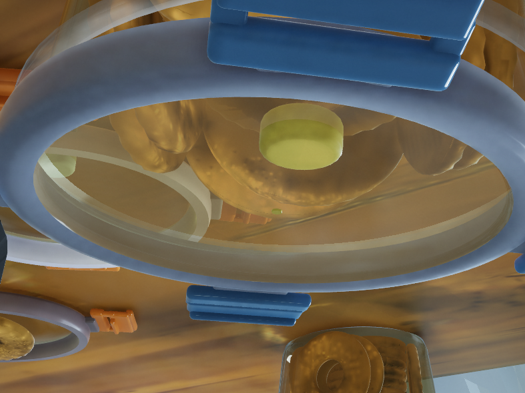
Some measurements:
When the clear lid at pixel (222, 134) and the clear biscuit container at pixel (311, 366) are compared by distance to the fingertips, the closer is the clear lid.
The point at (283, 149) sits 13.8 centimetres from the camera.
To be level with the point at (16, 334), the gripper must still advance 22.0 centimetres.
